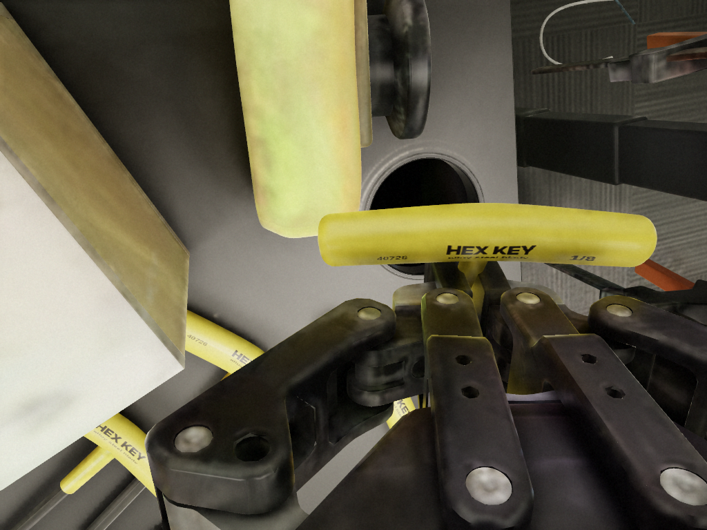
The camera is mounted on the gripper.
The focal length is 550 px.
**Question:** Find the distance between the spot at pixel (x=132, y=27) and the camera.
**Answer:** 26.6 centimeters

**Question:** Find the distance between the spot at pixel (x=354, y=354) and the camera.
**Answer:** 11.4 centimeters

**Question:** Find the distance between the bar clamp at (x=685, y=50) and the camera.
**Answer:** 37.8 centimeters

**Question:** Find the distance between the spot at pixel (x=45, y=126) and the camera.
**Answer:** 19.6 centimeters

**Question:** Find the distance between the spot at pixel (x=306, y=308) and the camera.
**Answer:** 33.3 centimeters

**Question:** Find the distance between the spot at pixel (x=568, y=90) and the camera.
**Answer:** 114.0 centimeters

